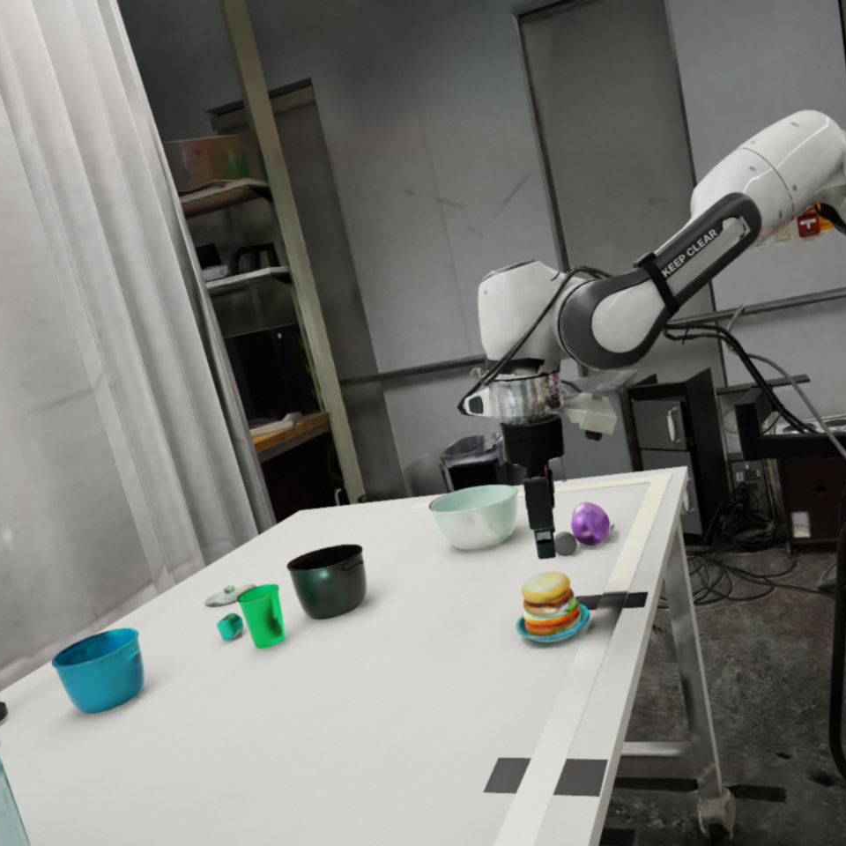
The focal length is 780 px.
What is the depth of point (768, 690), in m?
2.14
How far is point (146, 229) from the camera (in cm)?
203.9
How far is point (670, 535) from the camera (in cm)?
124.3
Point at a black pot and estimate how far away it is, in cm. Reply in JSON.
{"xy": [312, 575], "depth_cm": 116.3}
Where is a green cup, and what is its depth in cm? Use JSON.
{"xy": [270, 619], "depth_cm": 111.5}
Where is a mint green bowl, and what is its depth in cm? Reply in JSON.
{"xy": [475, 514], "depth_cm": 131.8}
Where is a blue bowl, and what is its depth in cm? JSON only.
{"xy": [89, 671], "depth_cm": 100.3}
